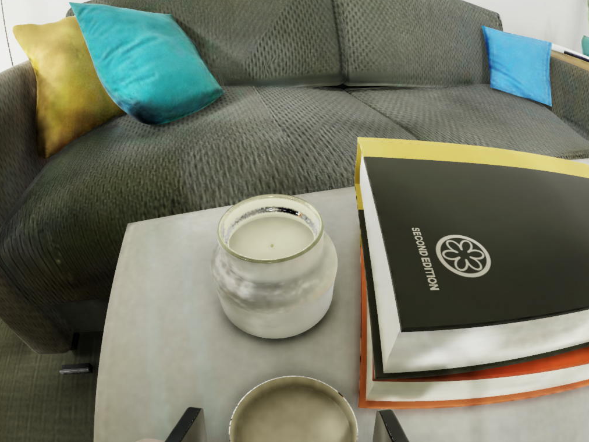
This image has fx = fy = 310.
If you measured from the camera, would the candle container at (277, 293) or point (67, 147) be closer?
The candle container at (277, 293)
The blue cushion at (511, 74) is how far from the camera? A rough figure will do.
0.79 m
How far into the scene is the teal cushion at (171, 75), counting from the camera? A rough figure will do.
0.48 m
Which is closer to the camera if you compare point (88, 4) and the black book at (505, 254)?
The black book at (505, 254)
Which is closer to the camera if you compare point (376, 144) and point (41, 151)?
Point (376, 144)
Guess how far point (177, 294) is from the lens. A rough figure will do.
0.21 m
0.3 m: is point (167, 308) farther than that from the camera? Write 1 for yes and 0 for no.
0
